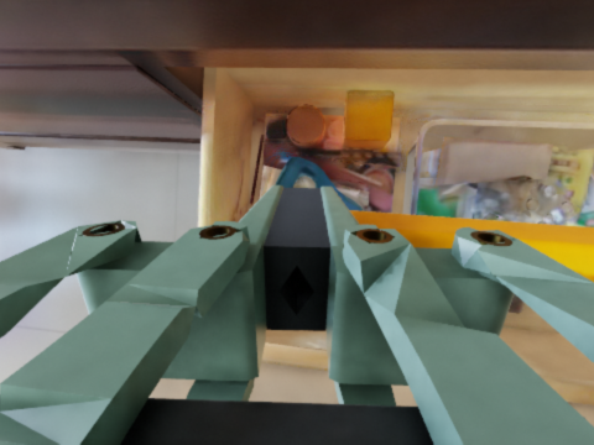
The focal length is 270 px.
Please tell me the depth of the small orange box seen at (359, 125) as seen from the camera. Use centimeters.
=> 31.1 centimeters.
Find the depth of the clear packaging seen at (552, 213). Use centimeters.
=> 30.3 centimeters.
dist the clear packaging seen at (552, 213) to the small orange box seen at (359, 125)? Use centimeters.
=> 24.0 centimeters.
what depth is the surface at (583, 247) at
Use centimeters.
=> 8.2 centimeters.
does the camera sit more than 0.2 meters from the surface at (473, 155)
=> Yes.
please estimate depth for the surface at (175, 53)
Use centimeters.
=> 18.7 centimeters.
